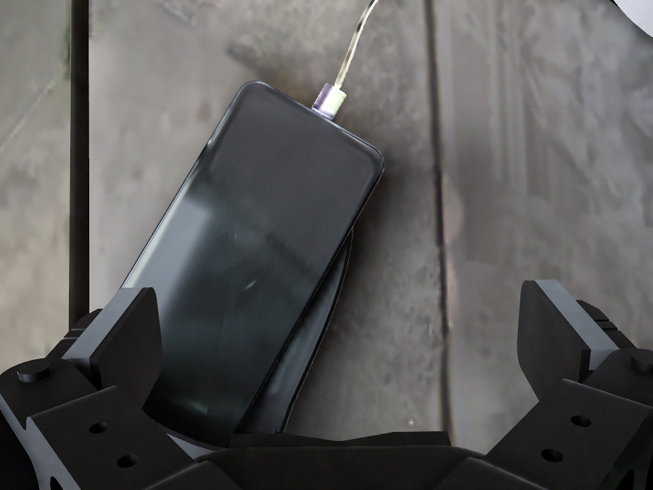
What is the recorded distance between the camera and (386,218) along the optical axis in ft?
1.008

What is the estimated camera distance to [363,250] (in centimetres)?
30.5

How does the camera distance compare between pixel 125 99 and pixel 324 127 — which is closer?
pixel 324 127

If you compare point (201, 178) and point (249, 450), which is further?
point (201, 178)

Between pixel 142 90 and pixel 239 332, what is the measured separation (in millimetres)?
126

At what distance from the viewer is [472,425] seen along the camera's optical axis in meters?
0.305

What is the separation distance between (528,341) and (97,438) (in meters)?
0.097

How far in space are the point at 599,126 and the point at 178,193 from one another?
0.693 feet

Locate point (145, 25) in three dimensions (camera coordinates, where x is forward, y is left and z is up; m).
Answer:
(0.301, 0.086, 0.104)

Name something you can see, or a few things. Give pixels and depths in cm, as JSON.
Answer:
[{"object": "white charging cable", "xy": [326, 99], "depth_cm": 27.4}]

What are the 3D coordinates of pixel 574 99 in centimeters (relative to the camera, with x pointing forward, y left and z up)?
(32.1, -12.6, 7.4)

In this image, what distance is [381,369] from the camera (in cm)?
30.3

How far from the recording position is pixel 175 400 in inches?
10.18

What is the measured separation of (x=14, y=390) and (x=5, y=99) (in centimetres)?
23.3

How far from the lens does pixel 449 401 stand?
305mm

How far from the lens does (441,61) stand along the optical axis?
31.5 centimetres

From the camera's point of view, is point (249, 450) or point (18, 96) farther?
point (18, 96)

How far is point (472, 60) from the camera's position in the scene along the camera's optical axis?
0.317m
